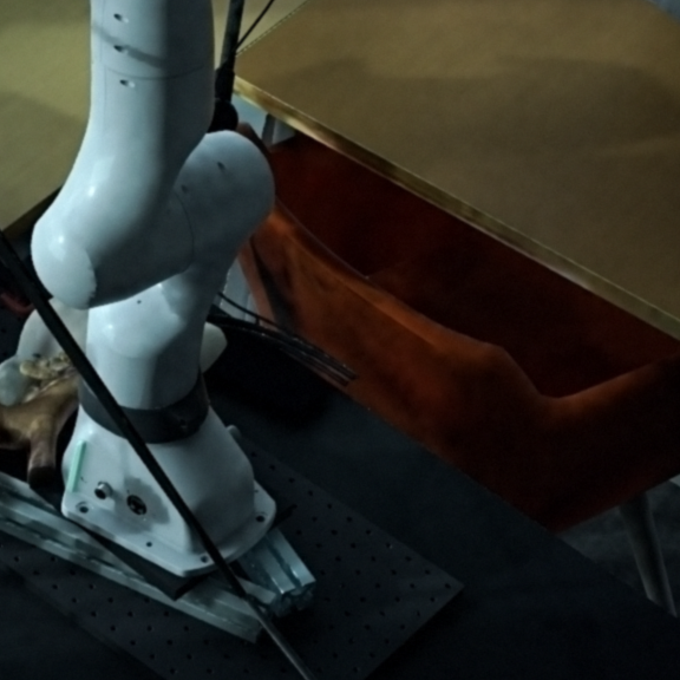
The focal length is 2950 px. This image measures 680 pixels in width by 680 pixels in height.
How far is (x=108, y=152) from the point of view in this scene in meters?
2.64

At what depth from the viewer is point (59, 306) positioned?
3073 mm

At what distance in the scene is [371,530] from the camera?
3.03 meters

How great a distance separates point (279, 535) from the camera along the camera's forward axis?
2953 mm

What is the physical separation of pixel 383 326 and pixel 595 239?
317 millimetres

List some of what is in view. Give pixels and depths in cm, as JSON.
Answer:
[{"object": "flat black rectangle", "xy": [294, 403], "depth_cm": 314.2}]

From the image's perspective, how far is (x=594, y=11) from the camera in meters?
3.74

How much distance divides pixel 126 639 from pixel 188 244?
1.388 ft

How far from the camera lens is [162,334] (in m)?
2.79

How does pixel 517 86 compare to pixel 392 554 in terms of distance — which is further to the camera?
pixel 517 86

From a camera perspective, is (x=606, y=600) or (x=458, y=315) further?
(x=458, y=315)

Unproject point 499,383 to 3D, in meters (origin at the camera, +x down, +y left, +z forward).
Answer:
(0.047, -0.175, 3.226)

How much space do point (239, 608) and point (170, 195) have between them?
0.45m

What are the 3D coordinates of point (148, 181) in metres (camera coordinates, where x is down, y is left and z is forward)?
(-0.142, 0.172, 2.645)

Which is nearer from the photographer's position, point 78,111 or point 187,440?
point 187,440

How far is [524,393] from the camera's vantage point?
10.737ft

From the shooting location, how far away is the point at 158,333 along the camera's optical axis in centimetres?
278.8

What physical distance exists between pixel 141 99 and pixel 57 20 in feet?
3.39
